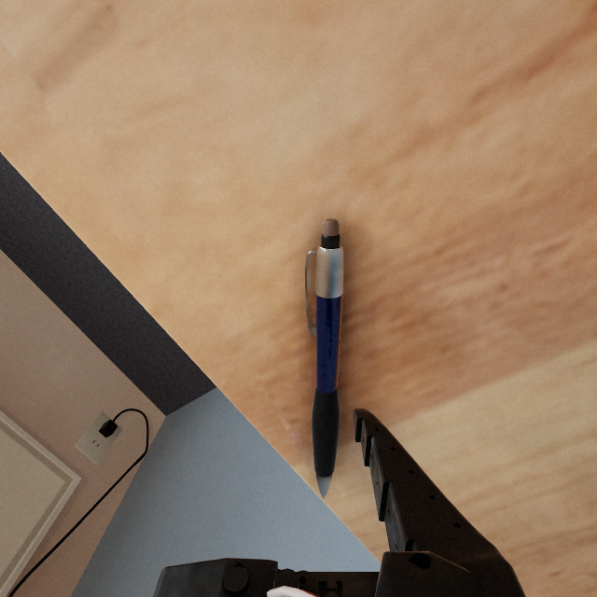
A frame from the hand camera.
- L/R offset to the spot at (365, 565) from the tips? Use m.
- right 0.069 meters
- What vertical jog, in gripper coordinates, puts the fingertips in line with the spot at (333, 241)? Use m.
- up 0.061 meters
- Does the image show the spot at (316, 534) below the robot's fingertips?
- yes
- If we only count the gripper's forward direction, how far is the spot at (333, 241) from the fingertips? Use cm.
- 2.0 centimeters
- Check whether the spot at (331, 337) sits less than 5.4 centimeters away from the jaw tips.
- yes
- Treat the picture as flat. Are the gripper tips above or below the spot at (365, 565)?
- above
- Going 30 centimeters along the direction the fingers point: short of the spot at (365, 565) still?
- no
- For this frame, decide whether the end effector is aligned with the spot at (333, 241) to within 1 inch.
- no
